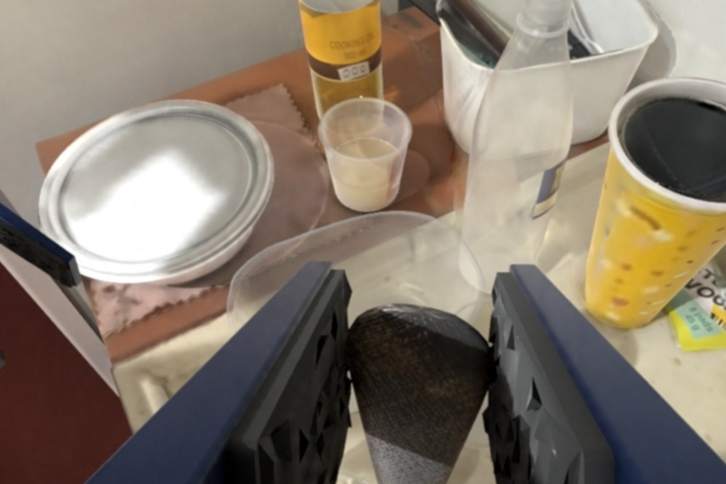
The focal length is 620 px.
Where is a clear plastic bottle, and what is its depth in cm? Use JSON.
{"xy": [532, 77], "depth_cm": 37.3}
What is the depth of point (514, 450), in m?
0.064
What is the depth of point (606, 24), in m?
0.604
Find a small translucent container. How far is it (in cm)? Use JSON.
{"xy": [369, 183], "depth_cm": 53.7}
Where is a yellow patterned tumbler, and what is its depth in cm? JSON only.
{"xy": [651, 260], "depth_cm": 42.4}
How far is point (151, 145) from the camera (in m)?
0.548
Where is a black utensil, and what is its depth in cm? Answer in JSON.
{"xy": [428, 2], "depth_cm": 54.4}
